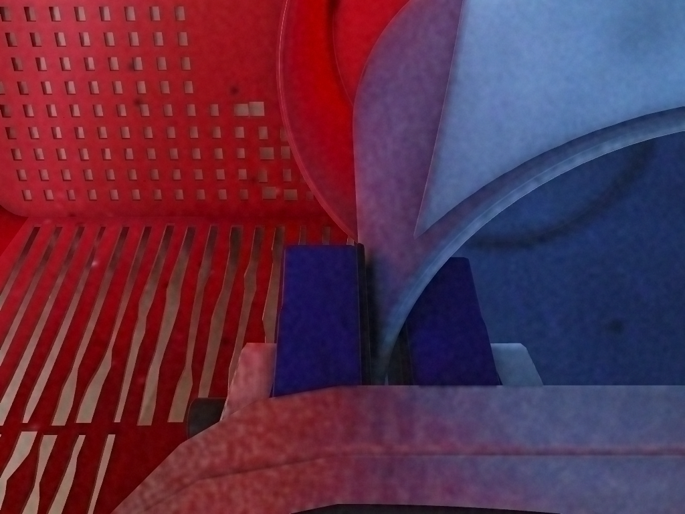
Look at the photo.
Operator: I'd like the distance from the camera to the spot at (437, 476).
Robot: ~2 cm
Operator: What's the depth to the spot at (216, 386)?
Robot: ~18 cm
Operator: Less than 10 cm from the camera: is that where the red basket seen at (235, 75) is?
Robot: No
